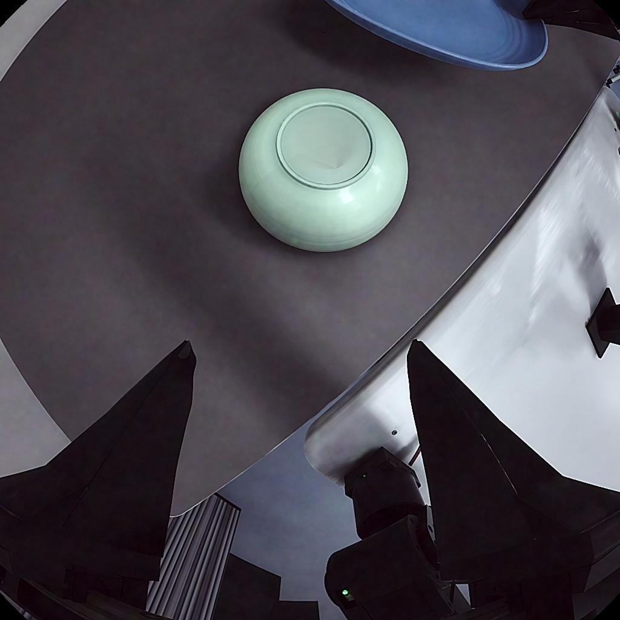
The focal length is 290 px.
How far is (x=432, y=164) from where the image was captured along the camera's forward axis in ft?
0.691

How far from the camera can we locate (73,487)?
0.119 feet

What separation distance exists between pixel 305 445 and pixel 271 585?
1784 millimetres

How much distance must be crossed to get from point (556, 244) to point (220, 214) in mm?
326

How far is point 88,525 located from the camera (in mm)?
35

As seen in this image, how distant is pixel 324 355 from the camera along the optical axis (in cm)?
23.8

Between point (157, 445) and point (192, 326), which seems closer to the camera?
point (157, 445)

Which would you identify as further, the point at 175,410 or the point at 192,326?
the point at 192,326

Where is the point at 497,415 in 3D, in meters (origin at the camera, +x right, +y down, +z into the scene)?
(0.196, 0.110, 0.244)

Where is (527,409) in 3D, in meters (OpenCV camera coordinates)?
(0.239, 0.110, 0.243)

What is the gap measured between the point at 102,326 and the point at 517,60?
430 mm

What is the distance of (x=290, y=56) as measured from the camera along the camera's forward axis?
193 mm

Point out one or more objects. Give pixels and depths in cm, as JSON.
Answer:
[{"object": "green bowl", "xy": [298, 153], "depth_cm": 15.8}]

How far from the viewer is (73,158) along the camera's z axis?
206 millimetres

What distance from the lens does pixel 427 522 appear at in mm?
137

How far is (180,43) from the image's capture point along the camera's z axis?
0.614ft

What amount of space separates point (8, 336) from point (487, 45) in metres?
0.608

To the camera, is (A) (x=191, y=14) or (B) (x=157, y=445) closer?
(B) (x=157, y=445)
